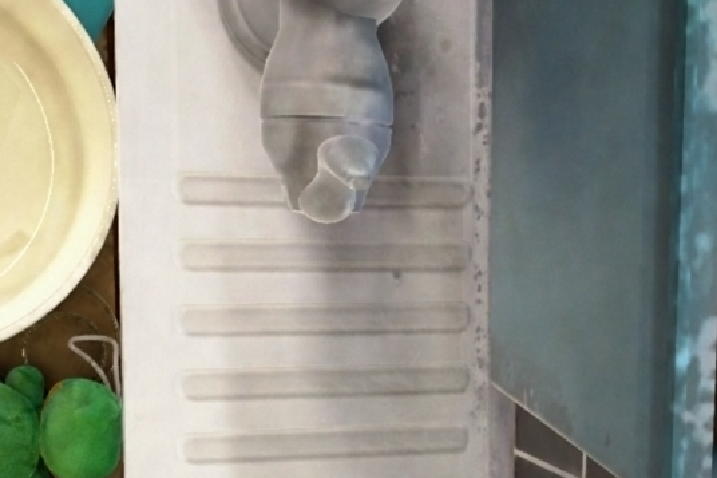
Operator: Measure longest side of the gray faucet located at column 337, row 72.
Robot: End to end, the gray faucet located at column 337, row 72 spans about 47 millimeters.
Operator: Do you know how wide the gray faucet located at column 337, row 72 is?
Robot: The span of the gray faucet located at column 337, row 72 from edge to edge is 32 millimeters.
